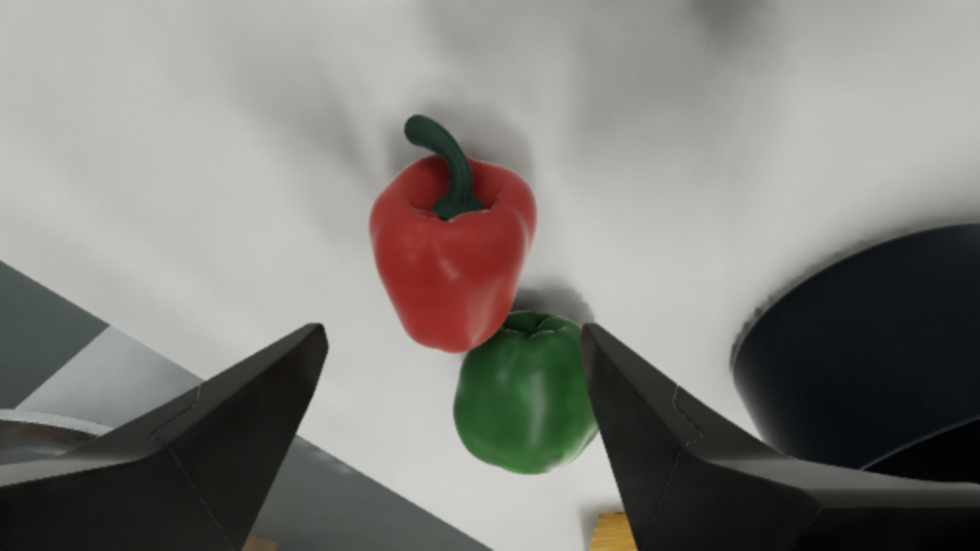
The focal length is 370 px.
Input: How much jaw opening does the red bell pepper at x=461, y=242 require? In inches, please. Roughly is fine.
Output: 2 in.
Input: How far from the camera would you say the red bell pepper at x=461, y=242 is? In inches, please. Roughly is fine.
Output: 4 in.
